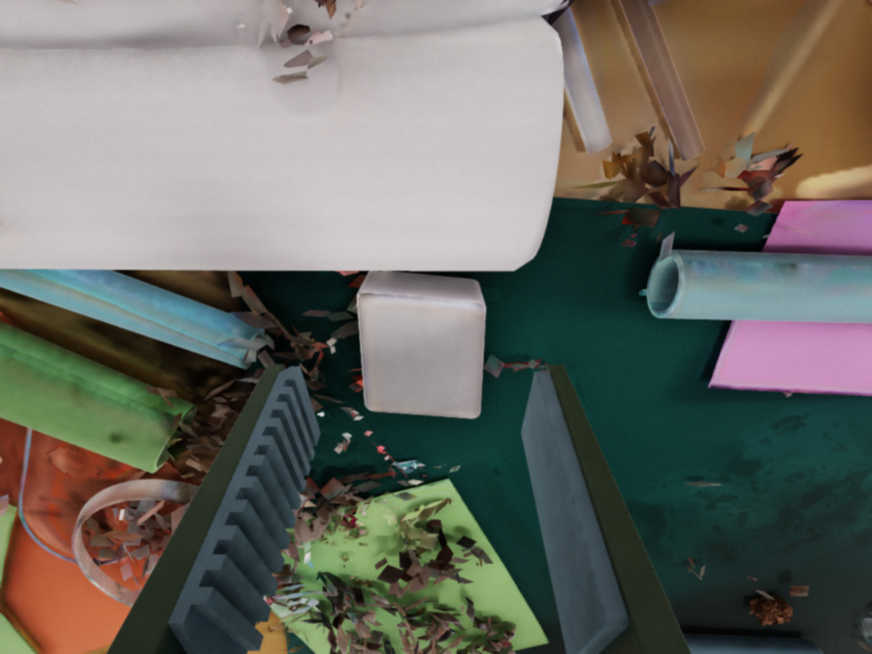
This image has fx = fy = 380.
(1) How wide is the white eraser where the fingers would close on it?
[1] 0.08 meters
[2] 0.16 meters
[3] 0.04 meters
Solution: [3] 0.04 meters
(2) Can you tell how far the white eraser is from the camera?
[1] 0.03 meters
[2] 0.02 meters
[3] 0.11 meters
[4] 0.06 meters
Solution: [3] 0.11 meters
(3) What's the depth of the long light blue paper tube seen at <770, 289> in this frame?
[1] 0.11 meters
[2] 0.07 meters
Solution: [1] 0.11 meters
